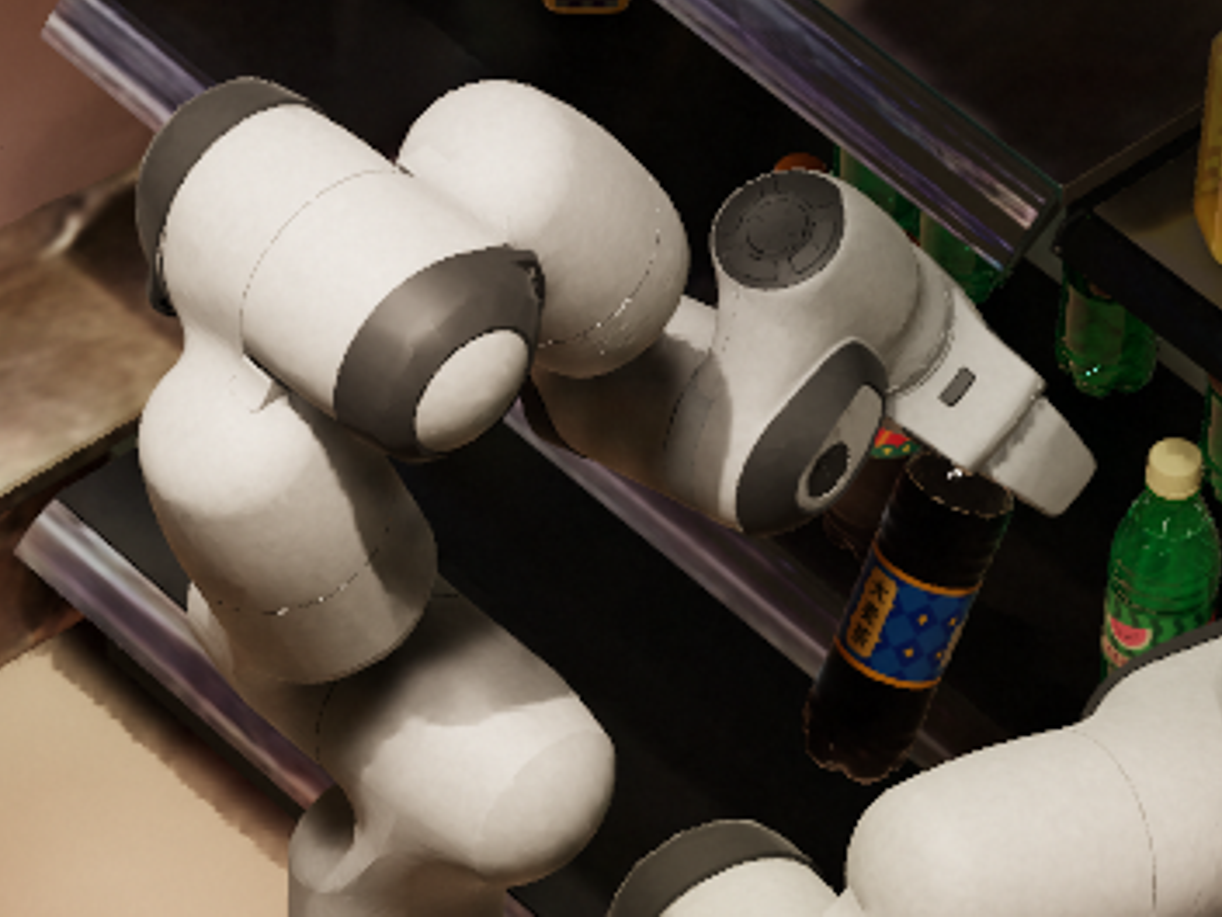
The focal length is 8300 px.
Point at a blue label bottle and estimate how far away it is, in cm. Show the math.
Pixel: (900, 644)
Opposite edges: (850, 598), (957, 642)
Size in pixels = sqrt((957 - 850)**2 + (642 - 598)**2) = 116 px
True size ~ 6.2 cm
Distance = focal length * true size / size in pixels = 8300 * 6.2 / 116 = 443.6 cm
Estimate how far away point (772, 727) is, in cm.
529.6
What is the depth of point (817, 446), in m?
4.16
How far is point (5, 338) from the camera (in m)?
5.51
